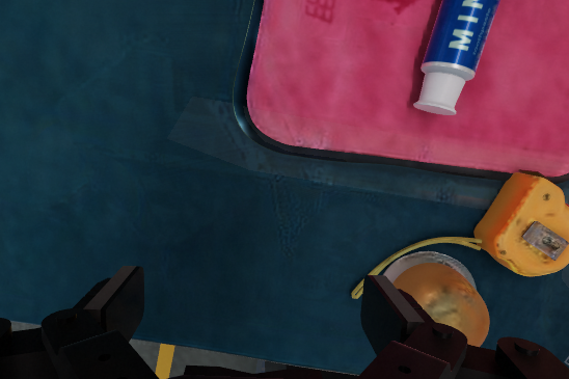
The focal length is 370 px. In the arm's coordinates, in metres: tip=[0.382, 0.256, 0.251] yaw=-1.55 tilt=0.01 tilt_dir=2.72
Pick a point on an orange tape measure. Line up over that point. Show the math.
Orange tape measure: at (515, 234)
Going straight down, the gripper lands at: (255, 197)
Offset right in the picture ~ 0.204 m
Offset up in the picture ~ -0.014 m
Picture right, in the arm's axes = (cos(yaw), sin(yaw)) = (cos(-1.55), sin(-1.55)) = (0.021, -1.000)
Picture up, in the arm's axes = (-sin(yaw), cos(yaw)) = (1.000, 0.021)
Move = offset right * picture right + offset up * picture up = 0.204 * (0.021, -1.000) + (-0.014) * (1.000, 0.021) = (-0.010, -0.204) m
Target = tip + move = (0.382, 0.256) + (-0.010, -0.204) = (0.372, 0.052) m
Length of the move = sqrt((-0.010)**2 + (-0.204)**2) = 0.204 m
Lined up before the move (within 0.02 m)? 0.204 >= 0.02, so no
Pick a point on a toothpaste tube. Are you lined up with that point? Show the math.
Toothpaste tube: at (452, 41)
Going straight down, the gripper lands at: (255, 197)
Offset right in the picture ~ 0.133 m
Offset up in the picture ~ 0.125 m
Picture right, in the arm's axes = (cos(yaw), sin(yaw)) = (cos(-1.55), sin(-1.55)) = (0.021, -1.000)
Picture up, in the arm's axes = (-sin(yaw), cos(yaw)) = (1.000, 0.021)
Move = offset right * picture right + offset up * picture up = 0.133 * (0.021, -1.000) + 0.125 * (1.000, 0.021) = (0.128, -0.130) m
Target = tip + move = (0.382, 0.256) + (0.128, -0.130) = (0.510, 0.126) m
Length of the move = sqrt(0.128**2 + (-0.130)**2) = 0.182 m
Lined up (within 0.02 m)? 0.182 >= 0.02, so no
